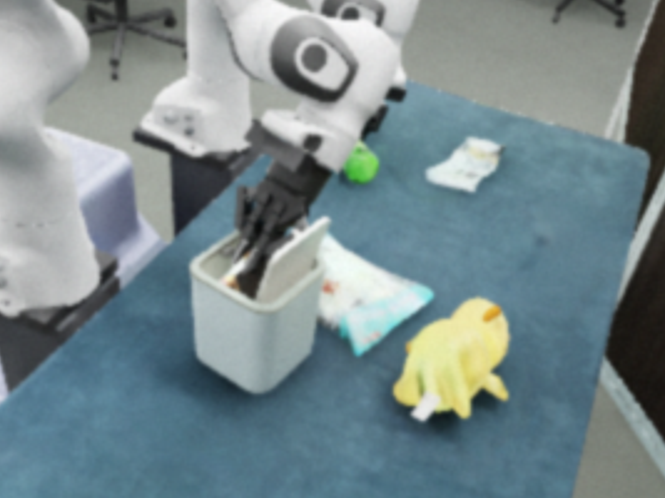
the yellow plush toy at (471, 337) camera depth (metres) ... 1.00
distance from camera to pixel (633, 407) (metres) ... 1.96
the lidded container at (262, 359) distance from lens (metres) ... 0.98
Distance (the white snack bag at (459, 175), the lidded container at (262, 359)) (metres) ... 0.67
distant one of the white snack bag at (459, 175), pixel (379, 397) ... white snack bag at (459, 175)
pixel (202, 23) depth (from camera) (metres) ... 1.31
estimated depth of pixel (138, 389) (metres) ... 1.02
